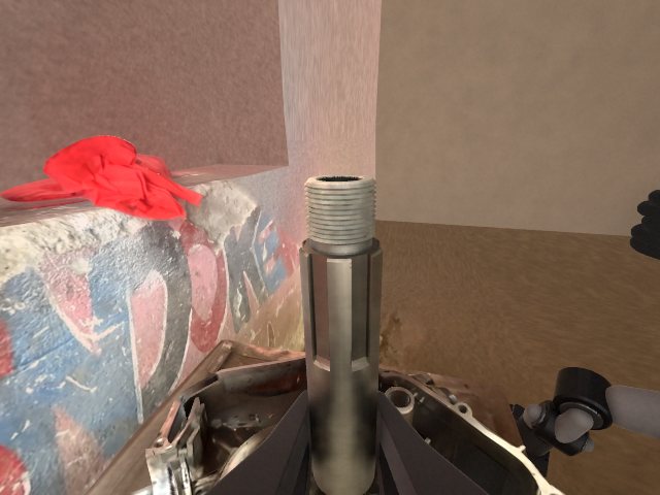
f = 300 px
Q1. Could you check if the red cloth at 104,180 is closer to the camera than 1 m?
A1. yes

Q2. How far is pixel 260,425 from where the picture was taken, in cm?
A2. 28.0 cm

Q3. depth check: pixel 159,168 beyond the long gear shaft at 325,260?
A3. yes

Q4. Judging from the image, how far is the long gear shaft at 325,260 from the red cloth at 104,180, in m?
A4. 0.495 m

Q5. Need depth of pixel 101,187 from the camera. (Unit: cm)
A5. 42.2 cm

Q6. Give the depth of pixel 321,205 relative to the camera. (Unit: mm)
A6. 65 mm

